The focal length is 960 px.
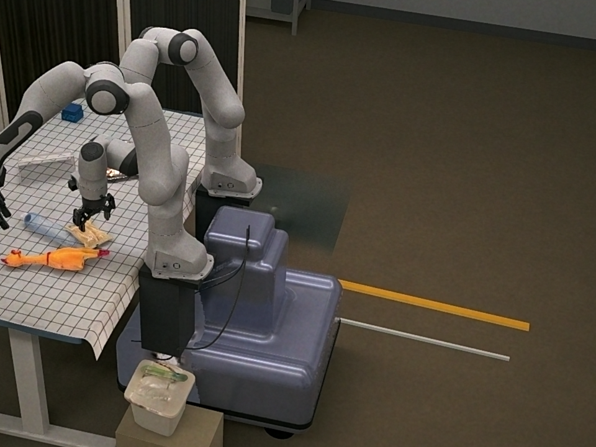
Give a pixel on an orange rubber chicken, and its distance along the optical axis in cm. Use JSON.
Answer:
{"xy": [15, 259], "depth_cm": 305.7}

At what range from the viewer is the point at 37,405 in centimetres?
334.1

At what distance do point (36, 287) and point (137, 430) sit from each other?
626 mm

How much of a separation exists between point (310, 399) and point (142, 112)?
1174 mm

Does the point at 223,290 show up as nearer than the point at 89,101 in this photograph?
No

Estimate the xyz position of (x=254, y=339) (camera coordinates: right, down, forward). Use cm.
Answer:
(-15.5, 40.9, 339.3)

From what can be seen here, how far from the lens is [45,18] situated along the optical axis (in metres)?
4.012

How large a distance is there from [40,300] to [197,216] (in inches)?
30.57

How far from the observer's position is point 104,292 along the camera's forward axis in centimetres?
301.2

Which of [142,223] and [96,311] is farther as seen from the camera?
[142,223]

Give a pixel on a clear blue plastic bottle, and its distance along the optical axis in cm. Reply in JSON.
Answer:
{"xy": [59, 236], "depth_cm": 315.9}

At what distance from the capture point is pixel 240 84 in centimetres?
446.7

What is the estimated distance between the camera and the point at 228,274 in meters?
3.285

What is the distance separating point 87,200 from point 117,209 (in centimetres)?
35.9

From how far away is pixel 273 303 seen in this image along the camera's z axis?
3347mm

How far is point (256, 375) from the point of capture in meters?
3.277

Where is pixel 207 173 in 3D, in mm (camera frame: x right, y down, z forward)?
(-327, -180, 3455)

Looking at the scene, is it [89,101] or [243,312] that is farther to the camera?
[243,312]

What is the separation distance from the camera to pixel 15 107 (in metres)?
4.136

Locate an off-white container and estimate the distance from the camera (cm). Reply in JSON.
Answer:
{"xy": [140, 391], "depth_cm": 322.3}

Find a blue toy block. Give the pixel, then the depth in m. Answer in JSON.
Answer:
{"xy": [69, 114], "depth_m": 3.824}
